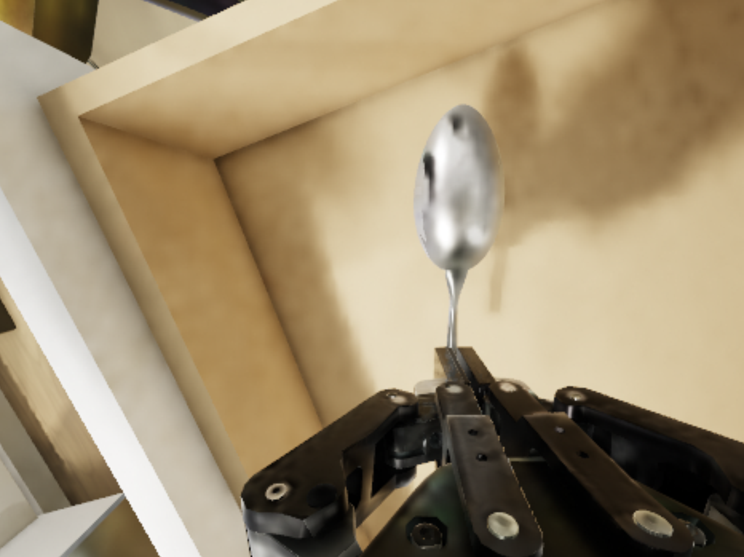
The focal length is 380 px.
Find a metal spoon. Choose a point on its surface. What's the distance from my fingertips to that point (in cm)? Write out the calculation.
Where the fingertips would meet: at (452, 373), depth ≈ 16.8 cm
Metal spoon: at (441, 190), depth ≈ 13.8 cm
Ahead = object depth - fingertip depth = 13.8 - 16.8 = -3.0 cm
Right of the fingertips ≈ -0.9 cm
Down from the fingertips ≈ -7.0 cm
Total distance = √(ahead² + right² + down²) = √((-3.0)² + (-0.9)² + (-7.0)²) = 7.7 cm
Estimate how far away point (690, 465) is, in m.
0.09
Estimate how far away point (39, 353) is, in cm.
114.5
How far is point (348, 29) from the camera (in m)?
0.16
